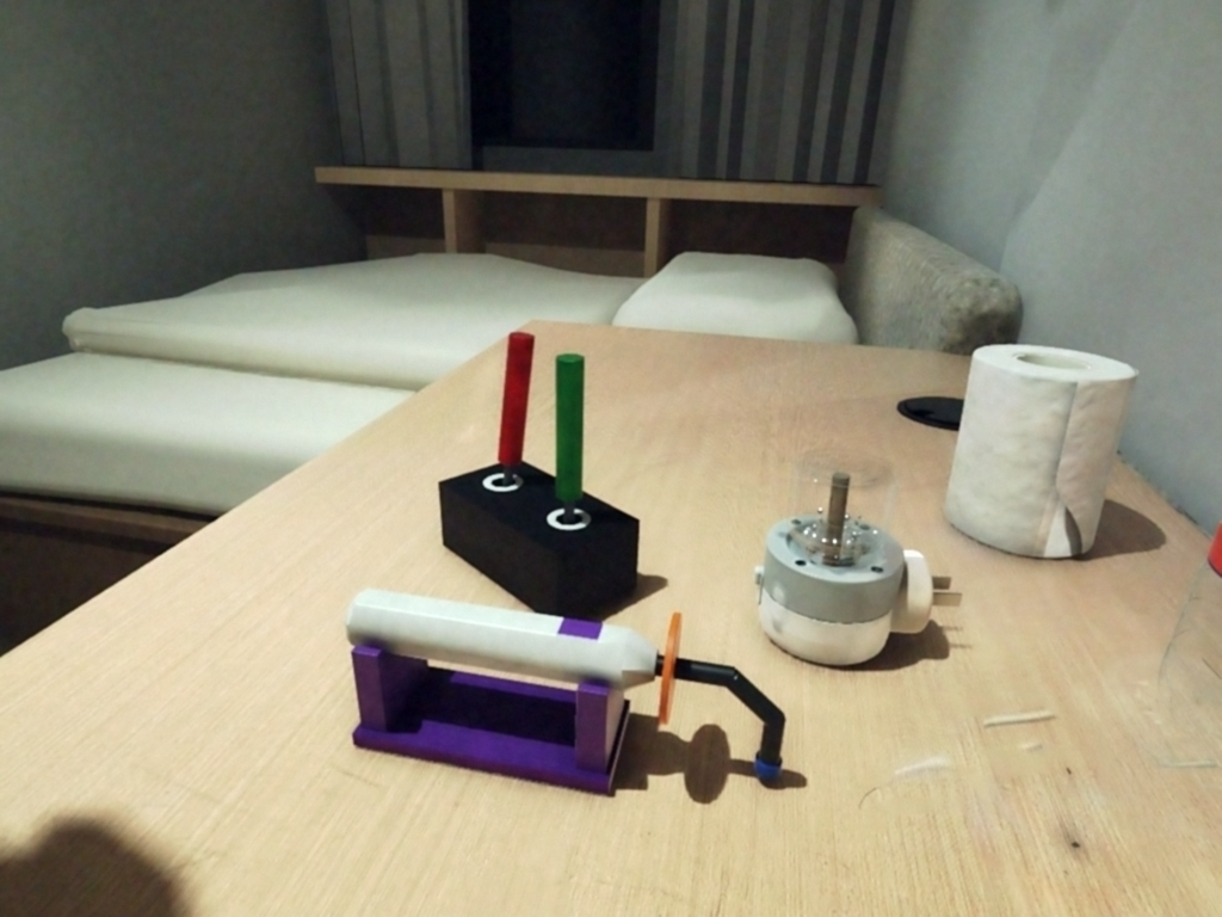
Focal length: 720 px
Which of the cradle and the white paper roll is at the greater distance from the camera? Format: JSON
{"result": "white paper roll"}

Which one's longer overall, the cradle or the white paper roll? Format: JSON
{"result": "white paper roll"}

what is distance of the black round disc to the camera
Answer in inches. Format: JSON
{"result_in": 23.1}

